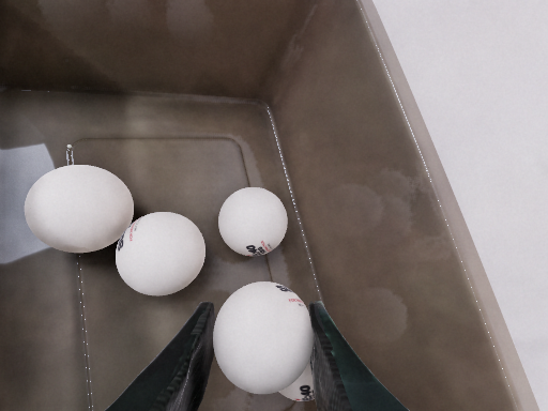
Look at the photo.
1. Please tell me whether the white table tennis ball at 245,340 or pixel 187,202 is farther from the camera. Answer in a sentence.
Pixel 187,202, it's more distant.
2. Please tell me whether pixel 431,258 or pixel 157,35 is farther from the camera. Answer in a sentence.
Pixel 157,35, it's more distant.
3. Please tell me whether pixel 25,225 or pixel 279,341 is farther from the camera. Answer in a sentence.
Pixel 25,225, it's more distant.
4. Please report the distance between the lens and pixel 400,370. Answer in a sentence.
That's 13.8 cm.
5. What's the distance between the white table tennis ball at 245,340 and pixel 25,225? Tell me briefly.
Straight line: 12.3 cm.
